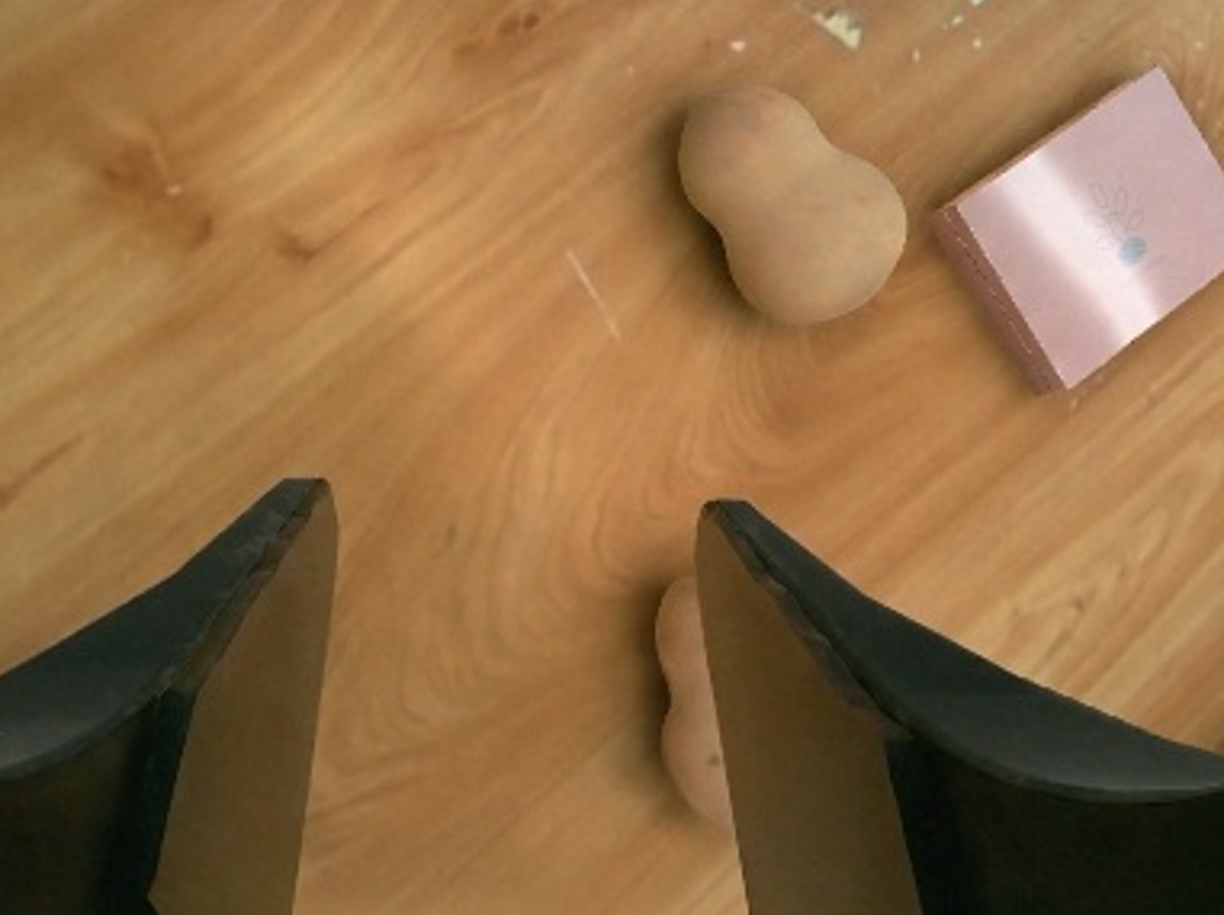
The pink flat case located at (1093, 229) lies at roughly 0.305 m from the camera.
Measured across, the pink flat case located at (1093, 229) comes to 0.052 m.
